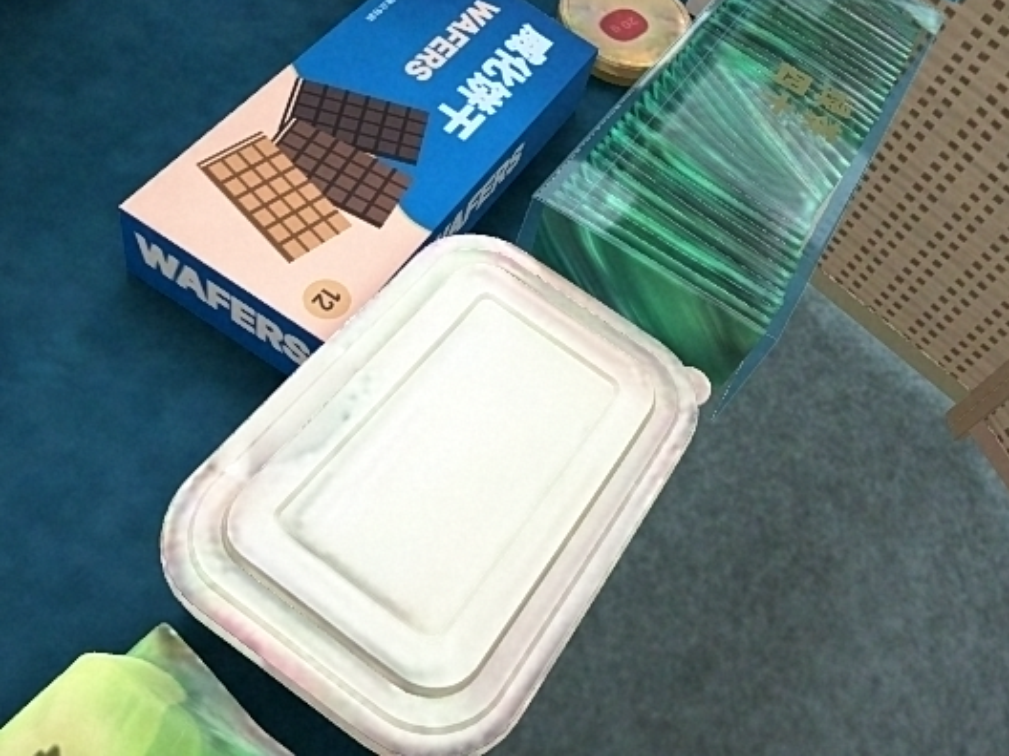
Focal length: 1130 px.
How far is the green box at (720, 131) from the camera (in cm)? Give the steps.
Actual size ≈ 10.9 cm
Edge pixels: (646, 71), (836, 225)
Apparent size = √((836 − 646)² + (225 − 71)²) = 245 px
Depth = focal length × actual size / apparent size = 1130 × 10.9 / 245 = 50.3 cm
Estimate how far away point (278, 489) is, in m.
0.375
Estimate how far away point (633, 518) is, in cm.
41.2
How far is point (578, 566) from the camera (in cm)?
39.4
